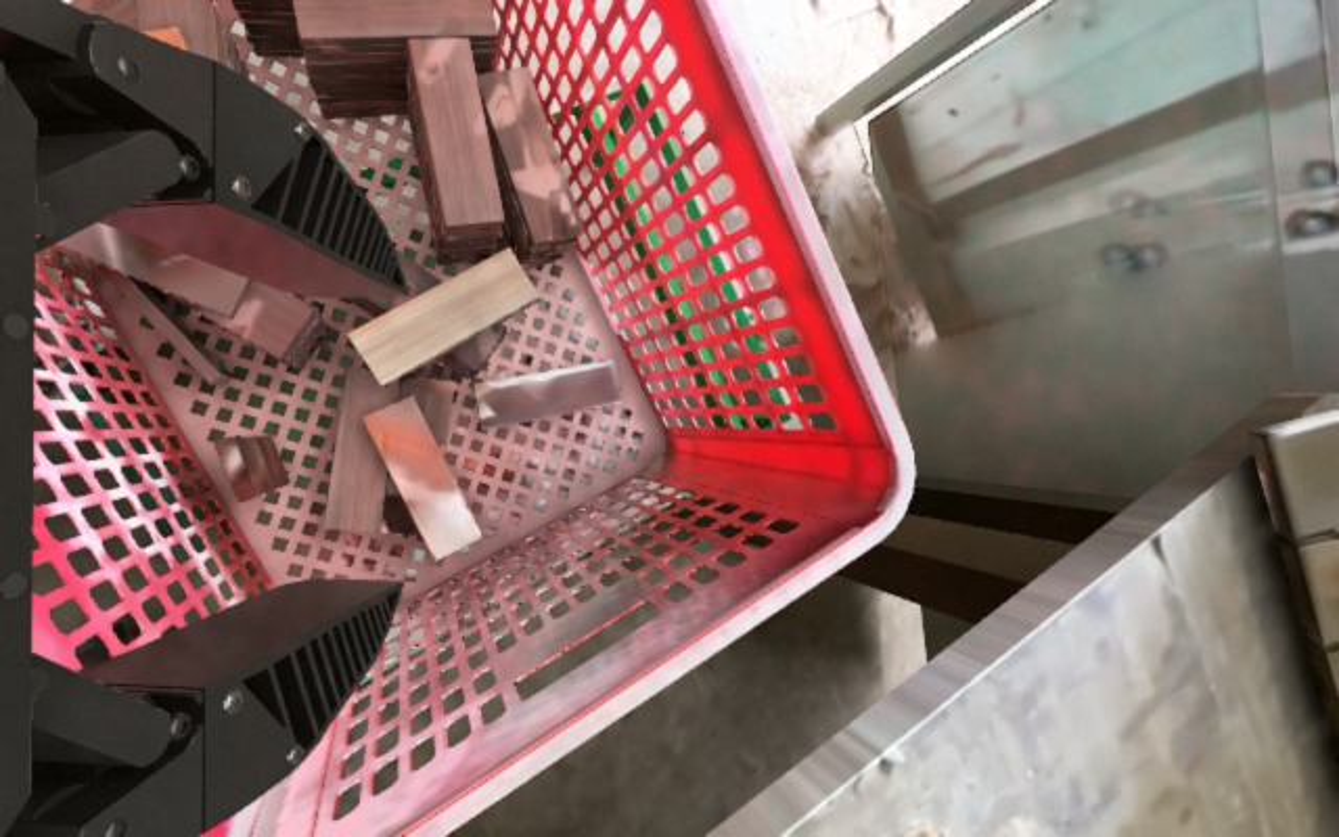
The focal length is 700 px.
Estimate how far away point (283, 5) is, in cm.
56.8
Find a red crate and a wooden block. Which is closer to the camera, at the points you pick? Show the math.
Red crate: pixel (848, 505), depth ≈ 43.1 cm
Wooden block: pixel (421, 482), depth ≈ 63.8 cm
Depths: 43.1 < 63.8
Closer to the camera: red crate
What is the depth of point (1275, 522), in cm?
29.5
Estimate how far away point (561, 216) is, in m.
0.608
